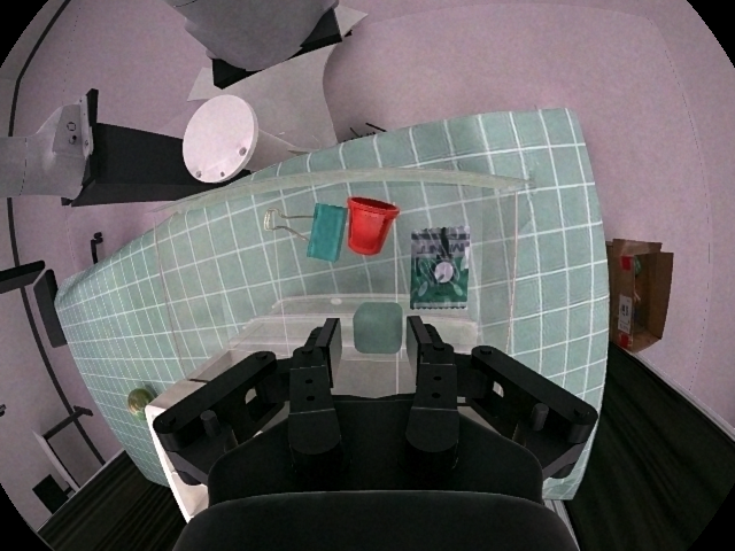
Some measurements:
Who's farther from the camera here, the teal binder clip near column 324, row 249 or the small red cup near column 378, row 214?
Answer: the teal binder clip
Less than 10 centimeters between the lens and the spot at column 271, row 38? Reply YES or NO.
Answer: NO
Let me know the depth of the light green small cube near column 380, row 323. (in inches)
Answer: 6.3 inches
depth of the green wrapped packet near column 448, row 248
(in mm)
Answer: 164 millimeters
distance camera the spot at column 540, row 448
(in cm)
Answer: 6.1 centimeters
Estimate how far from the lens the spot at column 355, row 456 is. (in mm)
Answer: 61 millimeters
